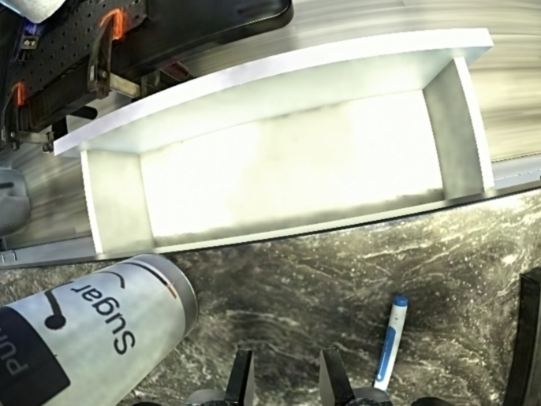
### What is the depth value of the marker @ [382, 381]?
17.3 cm.

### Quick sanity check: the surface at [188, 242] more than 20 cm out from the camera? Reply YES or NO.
YES.

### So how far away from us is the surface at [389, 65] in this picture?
23.6 cm.

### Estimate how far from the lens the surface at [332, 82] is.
26.9 cm.

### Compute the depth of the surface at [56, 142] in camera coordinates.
28.9 cm.

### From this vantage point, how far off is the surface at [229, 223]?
39.8 cm.

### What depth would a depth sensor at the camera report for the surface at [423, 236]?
17.4 cm.

